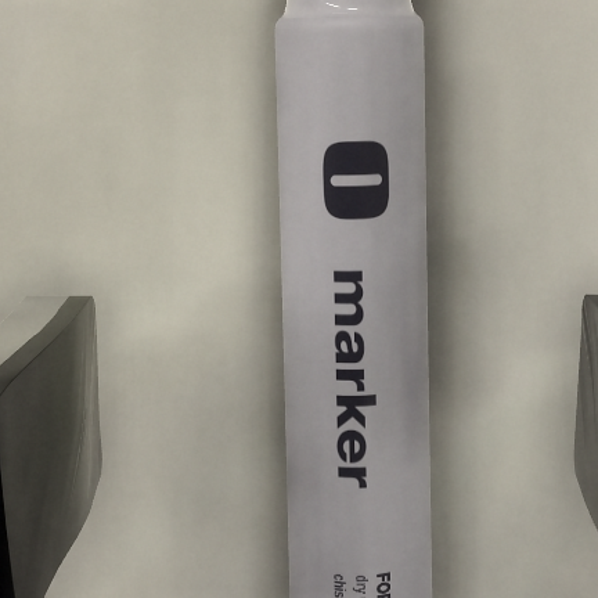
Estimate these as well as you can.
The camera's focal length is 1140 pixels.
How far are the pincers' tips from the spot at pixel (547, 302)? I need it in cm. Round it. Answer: 3
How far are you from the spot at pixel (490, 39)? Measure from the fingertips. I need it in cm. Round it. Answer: 4
